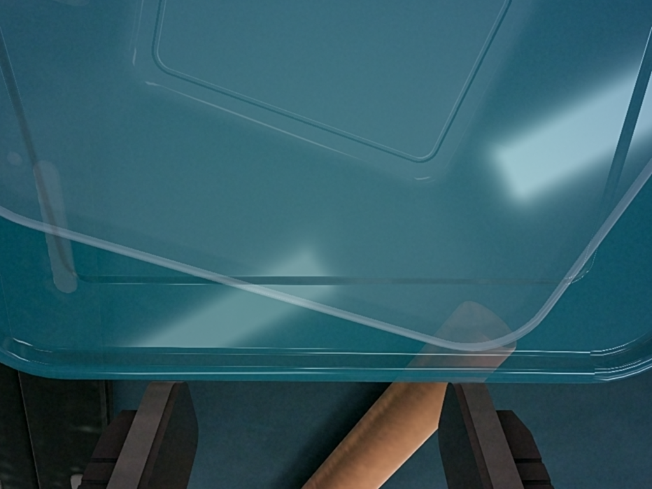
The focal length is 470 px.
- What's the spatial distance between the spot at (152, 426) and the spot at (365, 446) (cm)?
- 12.5 cm
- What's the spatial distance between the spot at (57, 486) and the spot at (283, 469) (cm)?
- 10.3 cm
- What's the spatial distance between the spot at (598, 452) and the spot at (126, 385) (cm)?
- 22.1 cm
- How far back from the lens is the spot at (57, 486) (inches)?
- 8.4 in
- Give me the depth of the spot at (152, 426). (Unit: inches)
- 3.4 in
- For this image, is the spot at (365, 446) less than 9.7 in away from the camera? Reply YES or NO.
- YES
